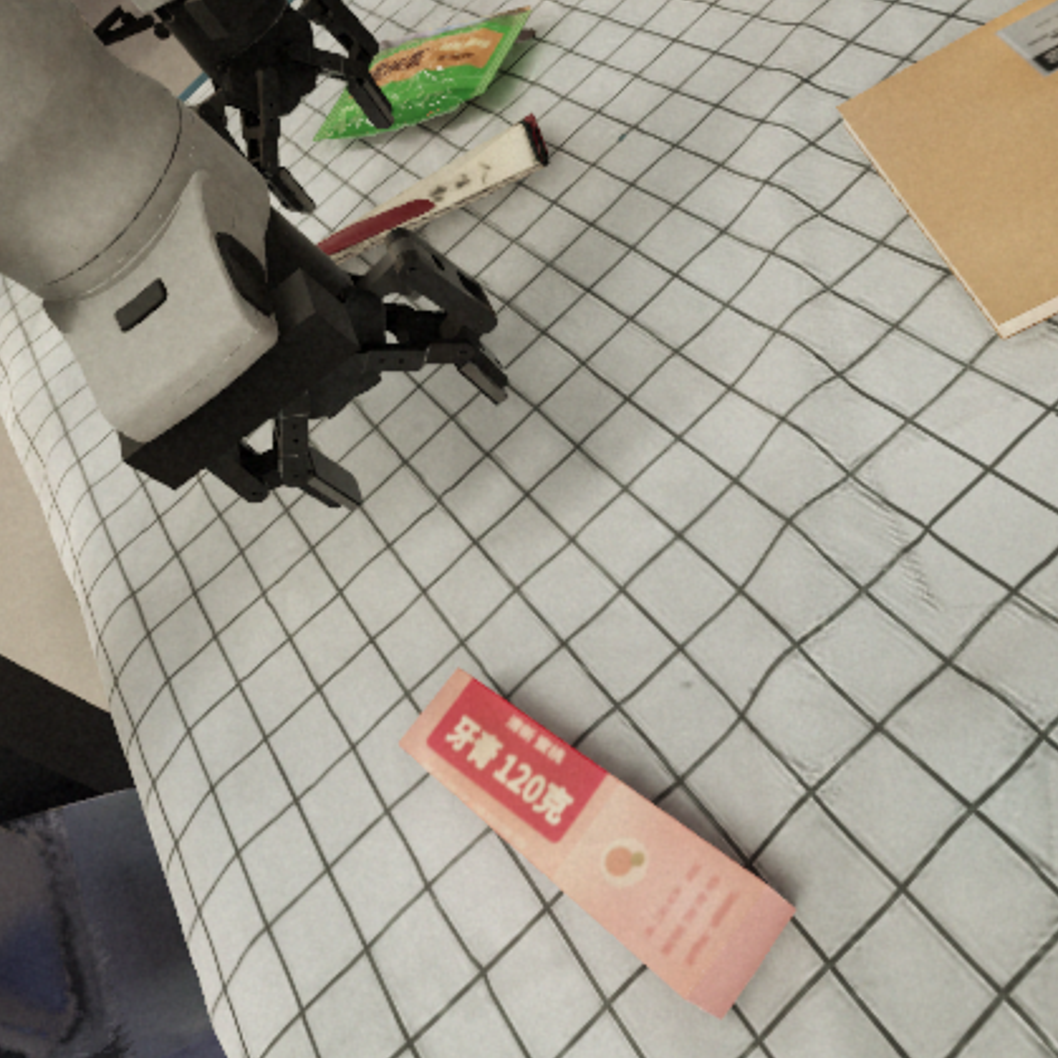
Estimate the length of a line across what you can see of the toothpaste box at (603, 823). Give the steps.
True size ≈ 4.7 cm
Edges: (556, 886), (630, 788)
Size in the image = sqrt((630 - 556)^2 + (886 - 788)^2) = 123 px
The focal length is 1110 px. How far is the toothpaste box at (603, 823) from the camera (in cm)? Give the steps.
Depth = focal length * true size / size in the image = 1110 * 4.7 / 123 = 42.4 cm
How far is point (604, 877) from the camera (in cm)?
42.1
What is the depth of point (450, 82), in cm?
87.4
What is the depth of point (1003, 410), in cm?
49.3
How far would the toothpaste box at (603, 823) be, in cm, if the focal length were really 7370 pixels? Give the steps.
Depth = focal length * true size / size in the image = 7370 * 4.7 / 123 = 281.6 cm
